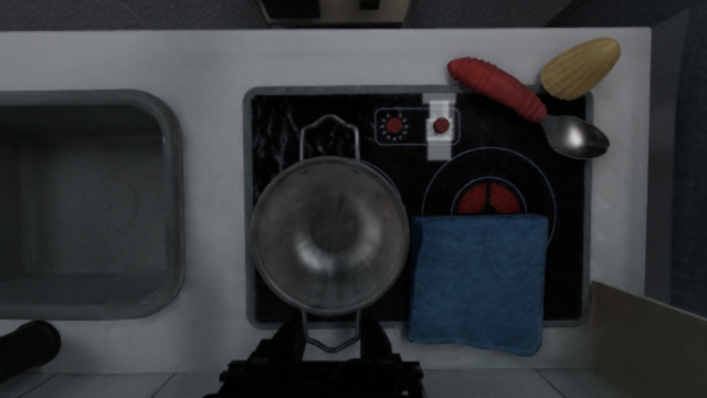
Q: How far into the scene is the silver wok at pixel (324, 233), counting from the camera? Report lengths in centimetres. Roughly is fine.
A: Its depth is about 17 centimetres.
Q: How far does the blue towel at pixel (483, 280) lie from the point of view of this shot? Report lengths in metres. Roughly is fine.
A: Estimated at 0.18 metres.
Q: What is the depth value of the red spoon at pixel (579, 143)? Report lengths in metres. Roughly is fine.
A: Around 0.18 metres.
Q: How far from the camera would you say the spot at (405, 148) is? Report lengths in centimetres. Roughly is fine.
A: Its depth is about 19 centimetres.
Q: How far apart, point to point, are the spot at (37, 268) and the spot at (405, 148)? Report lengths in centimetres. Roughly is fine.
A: It comes to 41 centimetres.
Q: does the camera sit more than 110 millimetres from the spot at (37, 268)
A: Yes.
